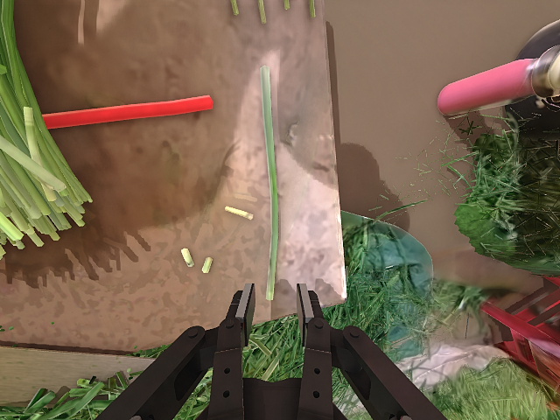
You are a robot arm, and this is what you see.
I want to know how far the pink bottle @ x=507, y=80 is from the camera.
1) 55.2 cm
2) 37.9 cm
2)
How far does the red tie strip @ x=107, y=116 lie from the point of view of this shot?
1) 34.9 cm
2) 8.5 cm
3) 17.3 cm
3)
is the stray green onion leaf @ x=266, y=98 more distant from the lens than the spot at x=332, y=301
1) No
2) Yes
1)
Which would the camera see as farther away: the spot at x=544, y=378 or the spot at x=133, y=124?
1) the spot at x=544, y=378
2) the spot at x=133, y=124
1)
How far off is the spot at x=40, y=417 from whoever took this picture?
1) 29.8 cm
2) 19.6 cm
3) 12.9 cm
2)
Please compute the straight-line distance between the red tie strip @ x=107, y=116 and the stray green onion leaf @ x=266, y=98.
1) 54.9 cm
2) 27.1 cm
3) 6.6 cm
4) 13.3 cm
4)
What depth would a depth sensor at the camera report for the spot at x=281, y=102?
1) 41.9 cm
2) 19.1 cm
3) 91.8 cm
2)
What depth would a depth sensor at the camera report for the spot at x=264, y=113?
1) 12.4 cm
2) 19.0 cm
2)
